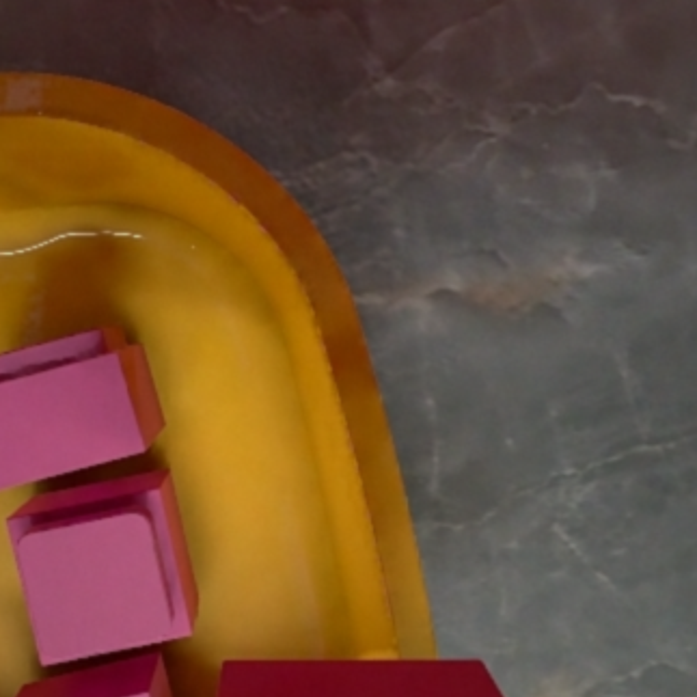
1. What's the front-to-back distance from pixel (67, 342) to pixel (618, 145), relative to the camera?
about 41 mm
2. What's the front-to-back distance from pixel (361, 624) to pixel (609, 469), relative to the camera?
about 28 mm
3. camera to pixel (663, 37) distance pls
about 189 mm
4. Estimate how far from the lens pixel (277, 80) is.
about 181 mm
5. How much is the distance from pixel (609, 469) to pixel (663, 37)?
about 96 mm
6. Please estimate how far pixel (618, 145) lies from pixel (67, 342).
about 126 mm
